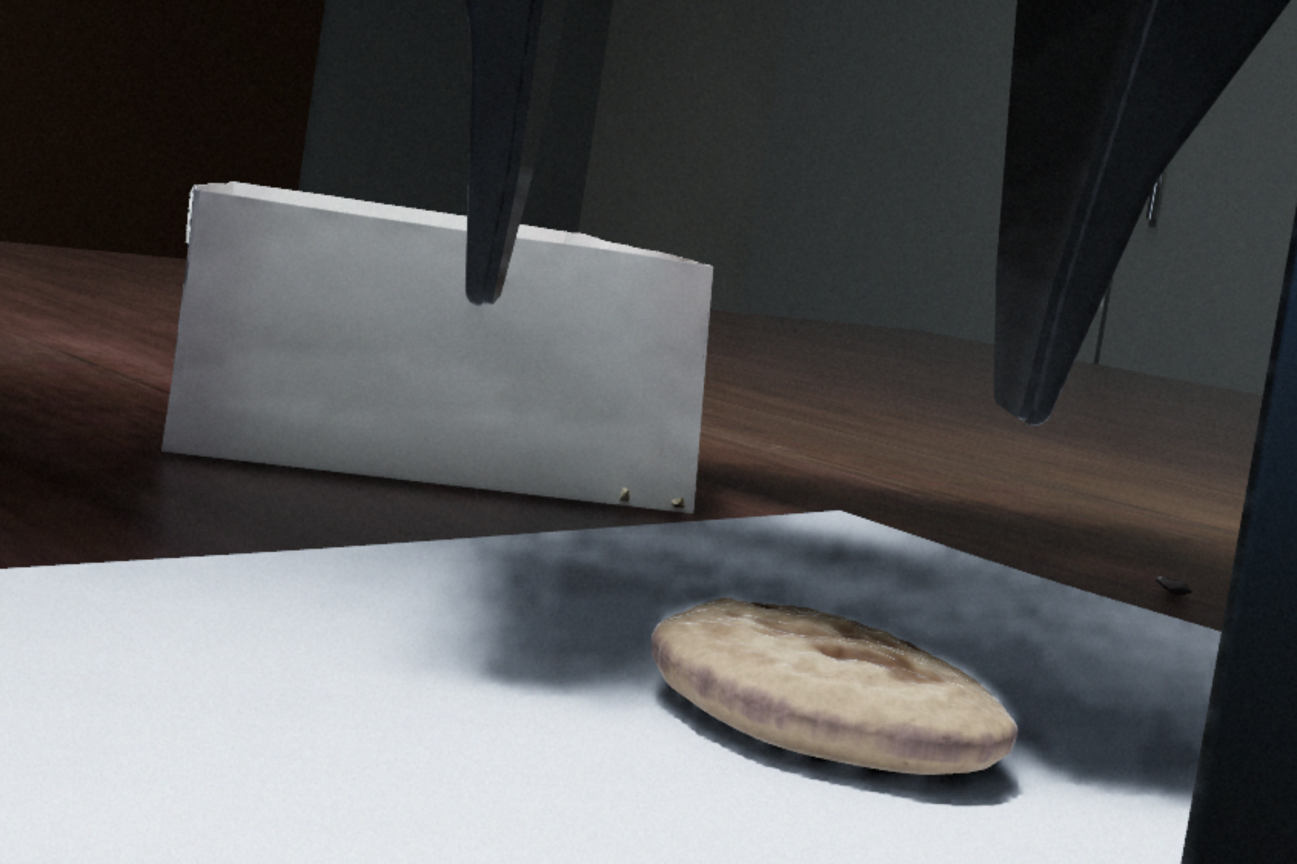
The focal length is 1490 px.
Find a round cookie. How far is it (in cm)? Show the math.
Pixel: (873, 689)
Edge pixels: (651, 640), (1017, 736)
Apparent size = sqrt((1017 - 651)^2 + (736 - 640)^2) = 378 px
Real size: about 3.9 cm
Distance = focal length * real size / apparent size = 1490 * 3.9 / 378 = 15.4 cm
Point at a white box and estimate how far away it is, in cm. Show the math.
Pixel: (300, 355)
Edge pixels: (179, 314), (705, 376)
Apparent size = sqrt((705 - 179)^2 + (376 - 314)^2) = 530 px
Real size: about 10.0 cm
Distance = focal length * real size / apparent size = 1490 * 10.0 / 530 = 28.1 cm
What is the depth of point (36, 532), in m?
0.207
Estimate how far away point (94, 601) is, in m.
0.171
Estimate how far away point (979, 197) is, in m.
2.028
